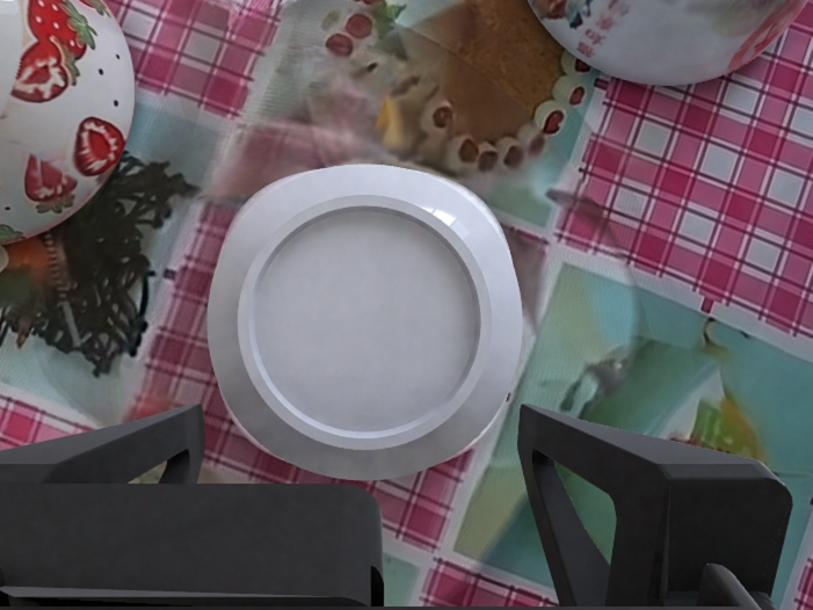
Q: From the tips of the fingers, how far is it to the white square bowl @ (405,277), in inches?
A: About 1.7 inches from the white square bowl @ (405,277).
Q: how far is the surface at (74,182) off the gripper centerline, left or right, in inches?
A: My estimate is 4.0 inches to the left.
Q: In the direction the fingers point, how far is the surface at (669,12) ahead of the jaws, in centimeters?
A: 6.4 centimeters forward.
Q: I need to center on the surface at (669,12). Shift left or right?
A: From what I can see, right.
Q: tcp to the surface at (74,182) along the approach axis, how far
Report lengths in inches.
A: Approx. 2.5 inches.
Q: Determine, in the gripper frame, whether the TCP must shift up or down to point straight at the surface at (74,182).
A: For pointing at the surface at (74,182), the required vertical shift in gripper coordinates is up.
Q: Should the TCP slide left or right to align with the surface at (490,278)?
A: Easy: right.
